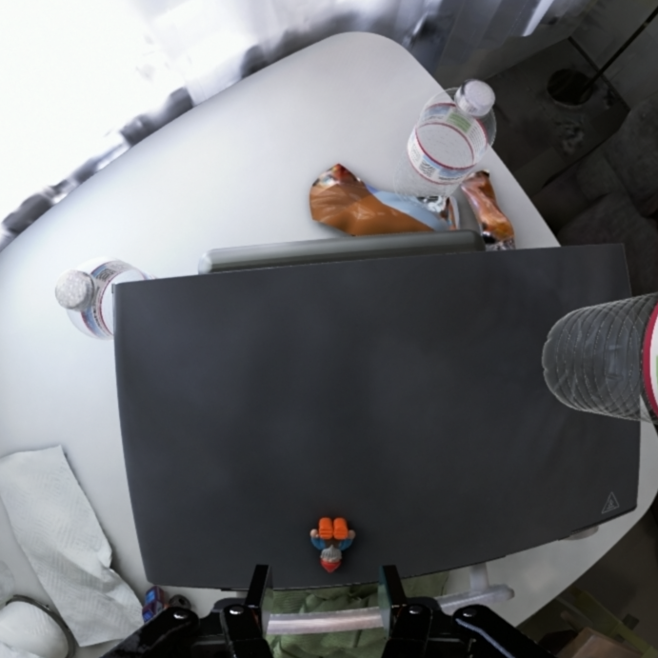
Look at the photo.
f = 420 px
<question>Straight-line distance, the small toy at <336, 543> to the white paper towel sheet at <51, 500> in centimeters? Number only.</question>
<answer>40.6</answer>
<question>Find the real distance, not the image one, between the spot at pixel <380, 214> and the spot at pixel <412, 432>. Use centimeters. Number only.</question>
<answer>25.1</answer>
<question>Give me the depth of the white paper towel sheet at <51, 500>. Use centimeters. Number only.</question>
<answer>41.2</answer>
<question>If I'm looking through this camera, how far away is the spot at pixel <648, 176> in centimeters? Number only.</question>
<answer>70.1</answer>
